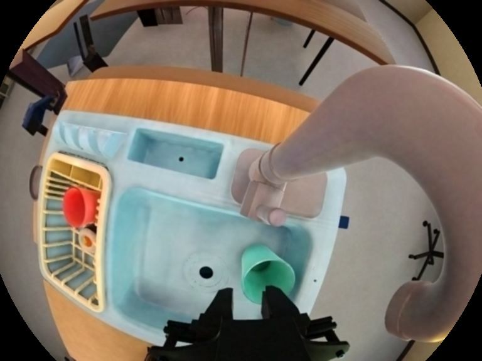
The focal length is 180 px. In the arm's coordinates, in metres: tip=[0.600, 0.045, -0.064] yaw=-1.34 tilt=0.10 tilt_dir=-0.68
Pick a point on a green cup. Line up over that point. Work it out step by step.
Green cup: pixel (253, 286)
Where the gripper would land: (243, 281)
Error right in the image ≈ 0.012 m
Error up in the image ≈ -0.015 m
Image right, in the arm's axes = (cos(yaw), sin(yaw)) = (cos(-1.34), sin(-1.34)) = (0.229, -0.973)
Image up, in the arm's axes = (-sin(yaw), cos(yaw)) = (0.973, 0.229)
Move = error right × image right + error up × image up = 0.012 × (0.229, -0.973) + (-0.015) × (0.973, 0.229) = (-0.012, -0.015) m
Target = tip + move = (0.600, 0.045) + (-0.012, -0.015) = (0.588, 0.030) m
Distance to move = √((-0.012)² + (-0.015)²) = 0.019 m
Lined up to begin with (within 0.02 m)? 0.019 < 0.02, so yes
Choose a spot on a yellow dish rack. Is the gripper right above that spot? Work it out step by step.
Yellow dish rack: pixel (101, 177)
Where the gripper would land: (243, 281)
Error right in the image ≈ -0.143 m
Error up in the image ≈ 0.097 m
Image right, in the arm's axes = (cos(yaw), sin(yaw)) = (cos(-1.34), sin(-1.34)) = (0.229, -0.973)
Image up, in the arm's axes = (-sin(yaw), cos(yaw)) = (0.973, 0.229)
Move = error right × image right + error up × image up = -0.143 × (0.229, -0.973) + 0.097 × (0.973, 0.229) = (0.062, 0.161) m
Target = tip + move = (0.600, 0.045) + (0.062, 0.161) = (0.662, 0.206) m
Distance to move = √(0.062² + 0.161²) = 0.173 m
Lined up (within 0.02 m)? 0.173 ≥ 0.02, so no
